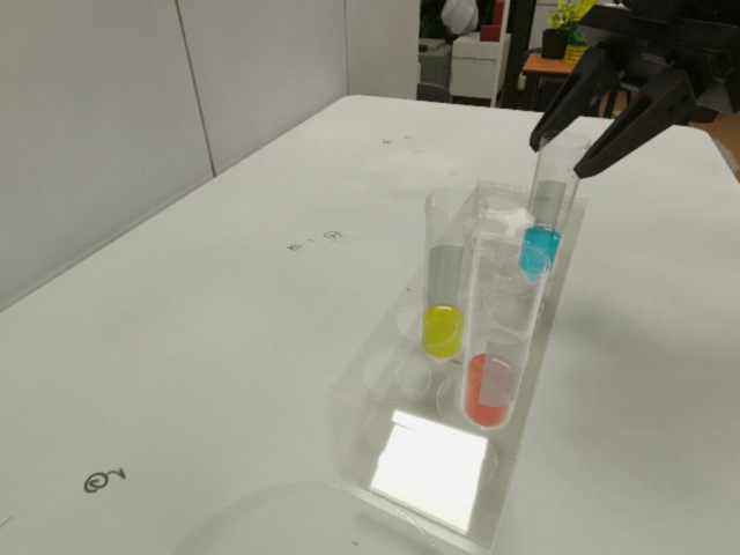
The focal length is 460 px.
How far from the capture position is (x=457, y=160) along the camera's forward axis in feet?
1.91

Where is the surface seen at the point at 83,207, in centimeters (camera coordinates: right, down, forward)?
(-25.3, -6.2, 40.4)

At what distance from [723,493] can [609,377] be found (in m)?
0.08

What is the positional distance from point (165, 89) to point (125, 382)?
0.31 meters

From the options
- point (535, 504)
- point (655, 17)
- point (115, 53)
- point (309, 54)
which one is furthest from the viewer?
point (309, 54)

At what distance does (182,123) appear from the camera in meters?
0.49

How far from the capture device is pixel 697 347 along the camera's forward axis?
0.31 m

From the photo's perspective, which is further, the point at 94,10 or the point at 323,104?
the point at 323,104

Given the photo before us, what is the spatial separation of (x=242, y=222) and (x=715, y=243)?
1.468ft

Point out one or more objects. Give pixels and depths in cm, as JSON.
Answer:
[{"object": "test tube", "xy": [548, 189], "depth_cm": 30.2}]

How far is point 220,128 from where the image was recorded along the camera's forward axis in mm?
549

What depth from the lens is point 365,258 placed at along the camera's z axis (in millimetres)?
406

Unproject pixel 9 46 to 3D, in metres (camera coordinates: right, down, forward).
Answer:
(-0.256, -0.164, 0.324)

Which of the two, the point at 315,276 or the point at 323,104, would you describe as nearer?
the point at 315,276

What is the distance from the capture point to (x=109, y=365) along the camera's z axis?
0.31 meters

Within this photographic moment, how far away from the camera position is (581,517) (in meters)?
0.22

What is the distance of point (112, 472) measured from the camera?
245mm

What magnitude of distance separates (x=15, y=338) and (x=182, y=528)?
213 millimetres
